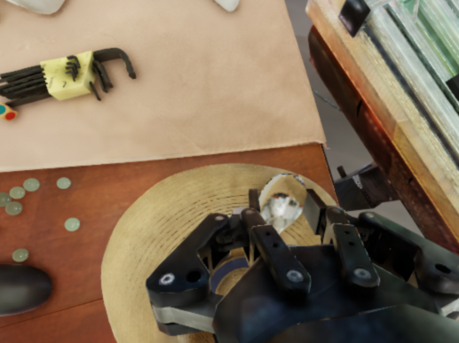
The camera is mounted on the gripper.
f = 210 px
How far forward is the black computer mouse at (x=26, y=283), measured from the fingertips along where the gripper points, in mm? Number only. 54
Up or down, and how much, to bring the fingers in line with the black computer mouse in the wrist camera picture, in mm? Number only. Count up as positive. -136
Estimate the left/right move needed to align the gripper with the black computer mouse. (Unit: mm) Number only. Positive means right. -313
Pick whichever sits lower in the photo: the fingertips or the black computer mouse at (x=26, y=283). the black computer mouse at (x=26, y=283)
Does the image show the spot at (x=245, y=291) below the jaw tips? yes
